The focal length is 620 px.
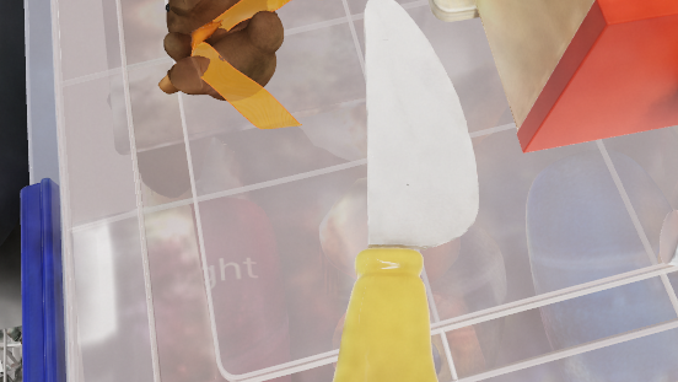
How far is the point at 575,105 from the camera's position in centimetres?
20.7

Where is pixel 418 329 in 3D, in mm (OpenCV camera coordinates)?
(16, 27, 121)

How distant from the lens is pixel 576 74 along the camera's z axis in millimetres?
185

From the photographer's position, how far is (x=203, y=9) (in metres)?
0.25

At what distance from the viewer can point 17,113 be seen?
35.4cm

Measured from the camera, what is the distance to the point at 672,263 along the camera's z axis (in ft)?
0.70

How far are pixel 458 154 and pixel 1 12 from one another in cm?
31.9

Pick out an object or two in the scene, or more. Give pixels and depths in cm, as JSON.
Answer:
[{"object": "small plush bear", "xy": [214, 36], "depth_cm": 25.2}]

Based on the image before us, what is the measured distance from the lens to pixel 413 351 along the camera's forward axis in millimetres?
118

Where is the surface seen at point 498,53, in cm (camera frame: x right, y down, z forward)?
(6.7, -5.7, 25.0)

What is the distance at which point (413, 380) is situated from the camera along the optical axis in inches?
4.56

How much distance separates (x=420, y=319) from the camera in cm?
12.2
